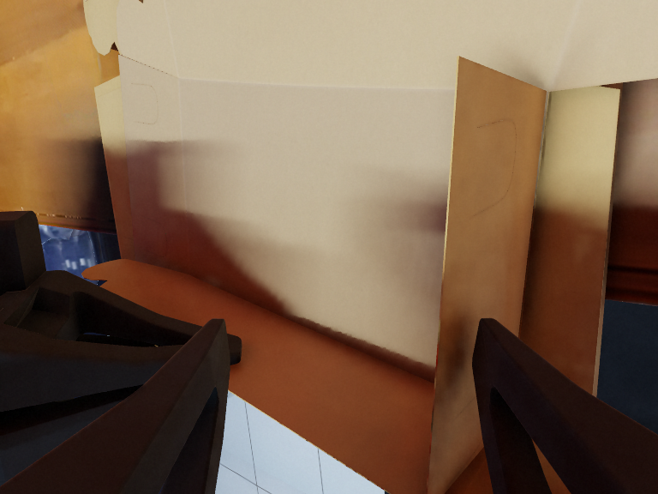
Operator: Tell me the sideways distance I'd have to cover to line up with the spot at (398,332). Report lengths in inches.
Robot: Right 0.7 in
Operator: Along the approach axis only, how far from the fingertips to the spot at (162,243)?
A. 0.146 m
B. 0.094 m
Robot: A
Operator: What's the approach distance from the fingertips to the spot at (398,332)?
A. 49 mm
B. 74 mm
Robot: A
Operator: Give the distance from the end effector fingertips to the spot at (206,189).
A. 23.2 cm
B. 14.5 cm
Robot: B
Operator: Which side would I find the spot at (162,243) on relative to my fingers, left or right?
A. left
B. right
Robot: A
